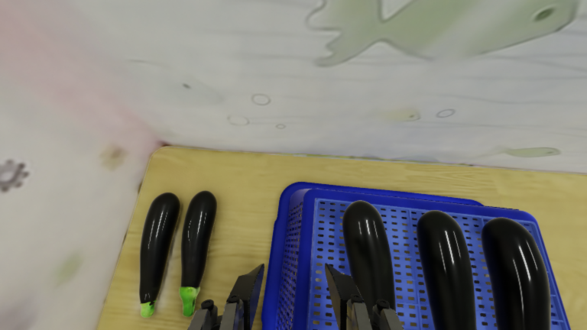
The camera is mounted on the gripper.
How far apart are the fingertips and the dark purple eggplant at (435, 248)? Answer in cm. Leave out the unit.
13.3
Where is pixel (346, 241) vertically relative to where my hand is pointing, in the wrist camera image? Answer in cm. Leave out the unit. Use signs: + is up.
+1.3
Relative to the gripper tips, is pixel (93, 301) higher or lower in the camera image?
lower
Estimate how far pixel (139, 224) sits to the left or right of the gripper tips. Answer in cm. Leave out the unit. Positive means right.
-24.2
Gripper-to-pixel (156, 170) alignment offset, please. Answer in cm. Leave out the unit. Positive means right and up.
[-23.7, +7.7]
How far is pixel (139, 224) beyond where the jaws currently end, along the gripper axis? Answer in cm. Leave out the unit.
15.1
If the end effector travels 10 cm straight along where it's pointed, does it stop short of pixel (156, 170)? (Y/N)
Y
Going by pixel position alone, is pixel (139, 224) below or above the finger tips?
above
